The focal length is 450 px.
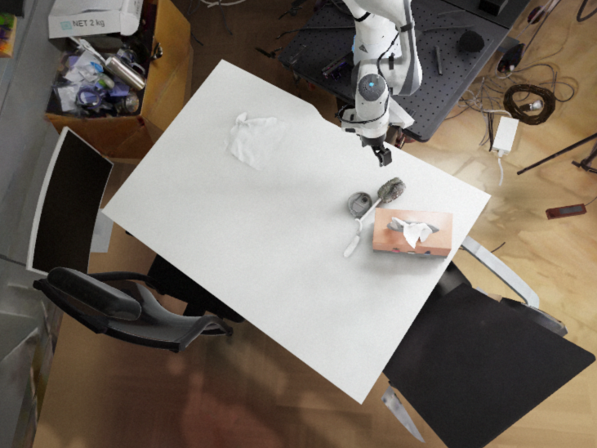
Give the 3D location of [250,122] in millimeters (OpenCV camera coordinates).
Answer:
(-187, -395, 1760)

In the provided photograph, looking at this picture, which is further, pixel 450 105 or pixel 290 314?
pixel 450 105

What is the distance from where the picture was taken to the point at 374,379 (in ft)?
4.61

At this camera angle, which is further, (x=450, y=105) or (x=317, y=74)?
(x=317, y=74)

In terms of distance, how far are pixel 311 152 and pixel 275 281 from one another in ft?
1.64

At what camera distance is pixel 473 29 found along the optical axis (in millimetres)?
1707

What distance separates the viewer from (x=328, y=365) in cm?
144.2

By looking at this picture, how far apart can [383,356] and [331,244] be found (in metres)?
0.40

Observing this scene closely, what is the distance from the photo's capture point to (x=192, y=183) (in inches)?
68.35

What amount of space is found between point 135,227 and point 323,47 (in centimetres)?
101.0

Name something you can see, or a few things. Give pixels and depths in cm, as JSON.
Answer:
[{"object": "white tissue", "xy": [258, 148], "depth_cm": 173.1}, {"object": "scrubber", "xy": [390, 189], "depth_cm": 154.4}]

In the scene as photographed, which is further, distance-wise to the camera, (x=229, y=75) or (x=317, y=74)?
(x=229, y=75)

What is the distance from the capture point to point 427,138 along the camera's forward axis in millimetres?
1614

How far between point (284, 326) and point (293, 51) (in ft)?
3.51

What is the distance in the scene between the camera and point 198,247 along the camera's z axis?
1647 mm

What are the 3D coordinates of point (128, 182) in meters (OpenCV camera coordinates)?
(-0.672, -0.163, 1.788)

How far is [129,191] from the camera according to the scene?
1774mm

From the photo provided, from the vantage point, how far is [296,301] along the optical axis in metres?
1.52
